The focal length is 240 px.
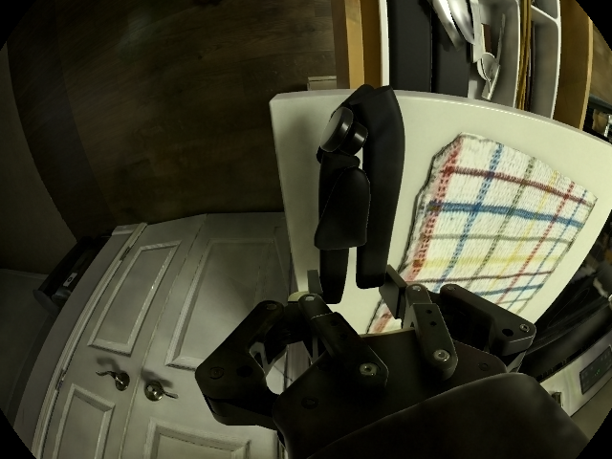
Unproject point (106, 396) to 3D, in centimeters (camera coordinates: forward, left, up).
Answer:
(46.3, 64.1, -53.6)

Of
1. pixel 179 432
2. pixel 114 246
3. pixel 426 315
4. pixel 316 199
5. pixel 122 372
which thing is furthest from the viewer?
pixel 114 246

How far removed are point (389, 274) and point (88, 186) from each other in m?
1.776

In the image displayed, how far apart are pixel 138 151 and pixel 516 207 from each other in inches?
55.73

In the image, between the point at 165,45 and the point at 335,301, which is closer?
the point at 335,301

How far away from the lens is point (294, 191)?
15.7cm

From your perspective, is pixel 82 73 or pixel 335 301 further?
pixel 82 73

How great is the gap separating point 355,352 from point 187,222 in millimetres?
1298

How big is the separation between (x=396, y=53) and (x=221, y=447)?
33.00 inches

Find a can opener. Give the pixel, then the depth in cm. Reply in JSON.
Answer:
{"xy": [371, 211], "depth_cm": 11.5}

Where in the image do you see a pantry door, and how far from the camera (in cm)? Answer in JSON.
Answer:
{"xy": [129, 325], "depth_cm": 69.7}

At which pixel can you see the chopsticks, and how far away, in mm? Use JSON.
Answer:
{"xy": [523, 79], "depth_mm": 193}

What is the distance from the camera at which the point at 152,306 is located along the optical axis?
2.496ft

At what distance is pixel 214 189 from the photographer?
46.21 inches

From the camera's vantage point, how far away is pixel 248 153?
106.1cm

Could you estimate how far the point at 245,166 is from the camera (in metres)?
1.102

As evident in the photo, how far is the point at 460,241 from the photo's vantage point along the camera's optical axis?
0.597 ft

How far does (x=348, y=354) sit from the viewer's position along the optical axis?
70 mm

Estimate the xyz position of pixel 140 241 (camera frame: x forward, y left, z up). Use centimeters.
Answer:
(114.6, 92.7, -6.7)

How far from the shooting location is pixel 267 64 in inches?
32.22
